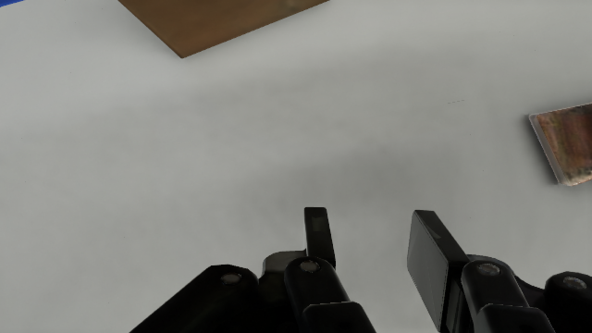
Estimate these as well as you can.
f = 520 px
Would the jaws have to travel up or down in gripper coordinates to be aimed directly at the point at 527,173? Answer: down
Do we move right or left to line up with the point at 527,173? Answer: right
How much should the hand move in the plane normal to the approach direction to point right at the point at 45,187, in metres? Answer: left: 0.218 metres / down: 0.073 metres
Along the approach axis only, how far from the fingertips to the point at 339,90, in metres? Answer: approx. 0.227 metres
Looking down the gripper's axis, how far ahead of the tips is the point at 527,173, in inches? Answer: approx. 6.6 inches
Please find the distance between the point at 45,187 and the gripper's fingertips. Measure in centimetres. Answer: approx. 33.5 centimetres
